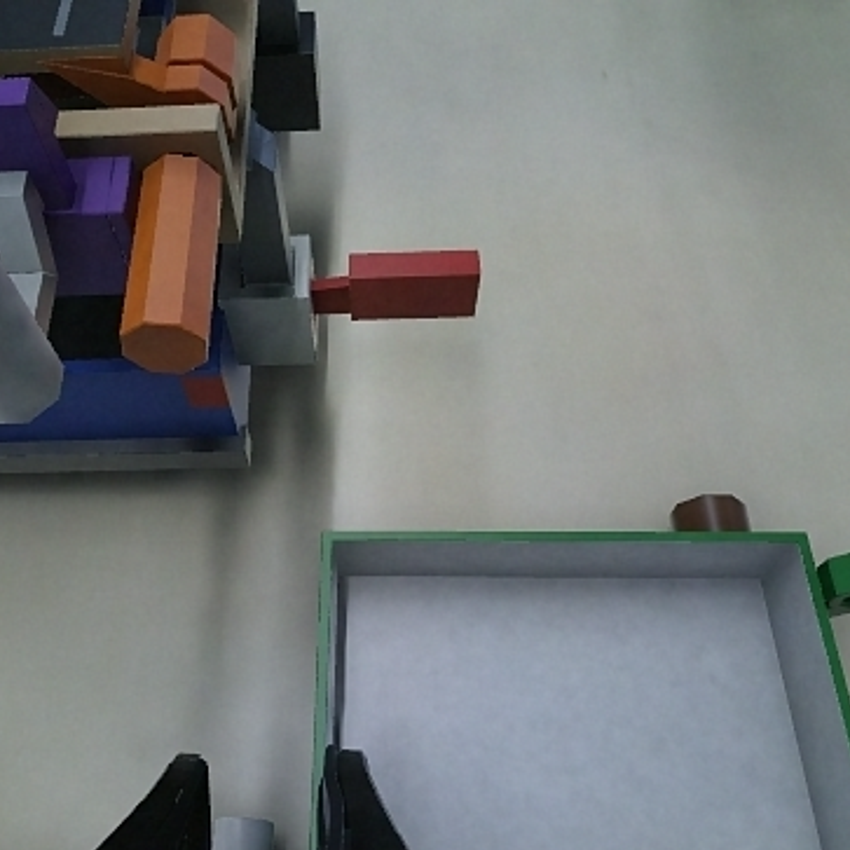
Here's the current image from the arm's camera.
The z-distance from the camera to the red block is 23 centimeters.
Measured across, the red block comes to 2 centimeters.
The estimated length of the red block is 5 centimeters.
